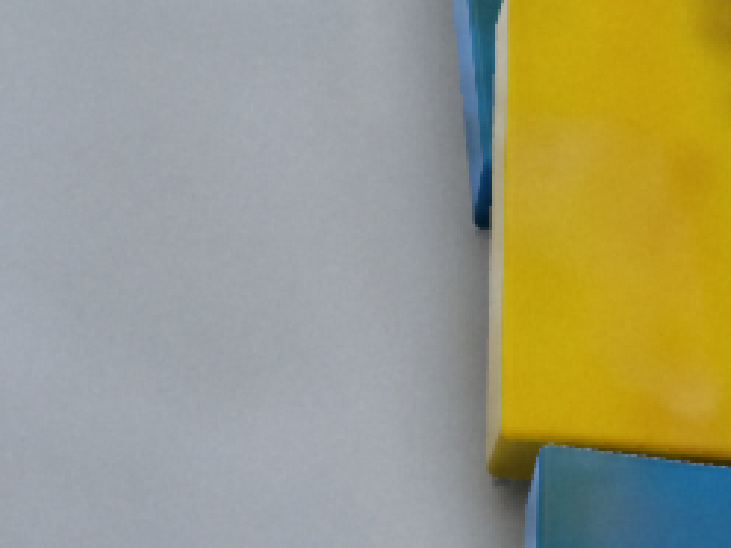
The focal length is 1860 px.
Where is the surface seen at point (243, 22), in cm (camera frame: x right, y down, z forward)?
(-1.2, -2.5, 18.2)

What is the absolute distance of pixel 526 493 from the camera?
0.468 ft

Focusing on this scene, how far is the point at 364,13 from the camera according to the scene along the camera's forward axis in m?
0.18

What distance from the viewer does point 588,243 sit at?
0.476ft

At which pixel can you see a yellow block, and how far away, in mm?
(585, 95), 152 mm

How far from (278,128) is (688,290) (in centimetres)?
4.5

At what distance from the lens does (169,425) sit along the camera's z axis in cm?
14.4

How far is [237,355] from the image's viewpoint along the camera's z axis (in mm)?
150

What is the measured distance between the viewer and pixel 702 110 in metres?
0.15

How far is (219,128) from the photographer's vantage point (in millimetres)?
170

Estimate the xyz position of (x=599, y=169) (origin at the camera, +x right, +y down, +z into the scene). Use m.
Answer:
(0.019, -0.008, 0.149)

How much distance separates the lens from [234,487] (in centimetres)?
14.0
